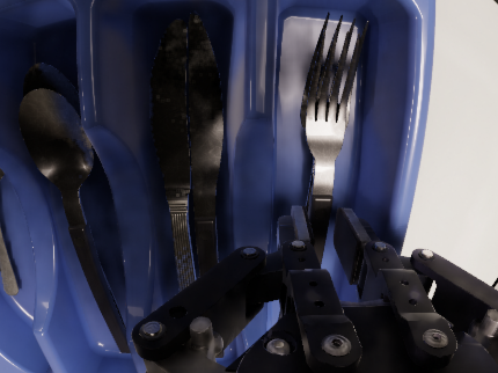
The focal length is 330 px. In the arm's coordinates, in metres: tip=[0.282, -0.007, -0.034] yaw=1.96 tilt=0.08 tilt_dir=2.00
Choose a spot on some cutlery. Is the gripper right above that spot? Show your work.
Cutlery: at (320, 211)
Spot straight below the gripper: (317, 219)
Offset right in the image ≈ 0.000 m
Offset up in the image ≈ 0.005 m
Image right, in the arm's axes = (cos(yaw), sin(yaw)) = (cos(1.96), sin(1.96)) = (-0.379, 0.925)
Image up, in the arm's axes = (-sin(yaw), cos(yaw)) = (-0.925, -0.379)
Move = offset right × image right + offset up × image up = 0.000 × (-0.379, 0.925) + 0.005 × (-0.925, -0.379) = (-0.005, -0.002) m
New position = tip + move = (0.282, -0.007) + (-0.005, -0.002) = (0.277, -0.009) m
Length of the move = √((-0.005)² + (-0.002)²) = 0.005 m
Lined up (within 0.02 m)? 0.005 < 0.02, so yes
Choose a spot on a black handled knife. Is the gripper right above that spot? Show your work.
Black handled knife: at (202, 129)
Spot straight below the gripper: (317, 219)
Offset right in the image ≈ -0.060 m
Offset up in the image ≈ 0.045 m
Image right, in the arm's axes = (cos(yaw), sin(yaw)) = (cos(1.96), sin(1.96)) = (-0.379, 0.925)
Image up, in the arm's axes = (-sin(yaw), cos(yaw)) = (-0.925, -0.379)
Move = offset right × image right + offset up × image up = -0.060 × (-0.379, 0.925) + 0.045 × (-0.925, -0.379) = (-0.019, -0.073) m
New position = tip + move = (0.282, -0.007) + (-0.019, -0.073) = (0.263, -0.080) m
Length of the move = √((-0.019)² + (-0.073)²) = 0.075 m
Lined up (within 0.02 m)? 0.075 ≥ 0.02, so no
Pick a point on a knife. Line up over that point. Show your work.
Knife: at (169, 118)
Spot straight below the gripper: (317, 219)
Offset right in the image ≈ -0.077 m
Offset up in the image ≈ 0.052 m
Image right, in the arm's axes = (cos(yaw), sin(yaw)) = (cos(1.96), sin(1.96)) = (-0.379, 0.925)
Image up, in the arm's axes = (-sin(yaw), cos(yaw)) = (-0.925, -0.379)
Move = offset right × image right + offset up × image up = -0.077 × (-0.379, 0.925) + 0.052 × (-0.925, -0.379) = (-0.019, -0.091) m
New position = tip + move = (0.282, -0.007) + (-0.019, -0.091) = (0.263, -0.098) m
Length of the move = √((-0.019)² + (-0.091)²) = 0.093 m
Lined up already (within 0.02 m)? 0.093 ≥ 0.02, so no
